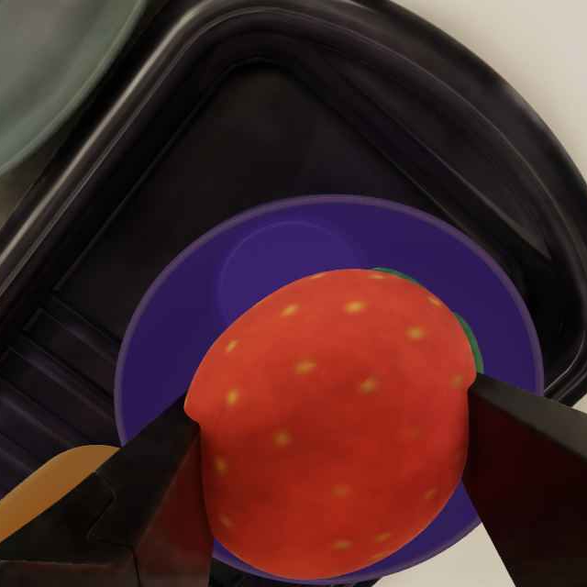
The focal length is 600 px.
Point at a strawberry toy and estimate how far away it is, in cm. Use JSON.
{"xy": [346, 470], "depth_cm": 8.2}
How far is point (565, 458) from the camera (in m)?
0.07
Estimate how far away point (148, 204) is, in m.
0.18
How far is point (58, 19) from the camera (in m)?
0.16
